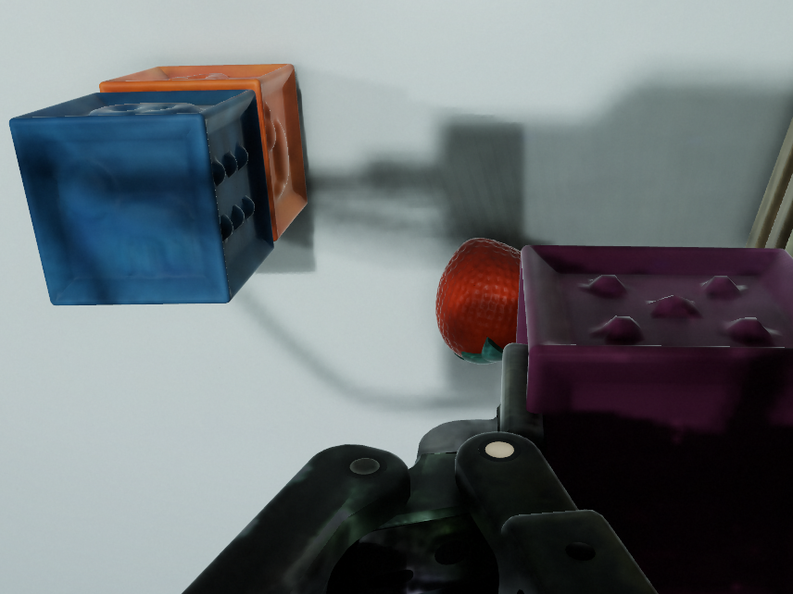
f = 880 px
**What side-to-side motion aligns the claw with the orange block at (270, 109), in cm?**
Left by 11.4 cm

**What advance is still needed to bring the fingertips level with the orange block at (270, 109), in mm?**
~165 mm

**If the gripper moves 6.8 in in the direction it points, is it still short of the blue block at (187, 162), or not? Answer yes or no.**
No

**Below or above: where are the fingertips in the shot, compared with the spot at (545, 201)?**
Below

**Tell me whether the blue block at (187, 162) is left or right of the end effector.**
Left

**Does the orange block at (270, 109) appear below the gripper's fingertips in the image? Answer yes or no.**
No

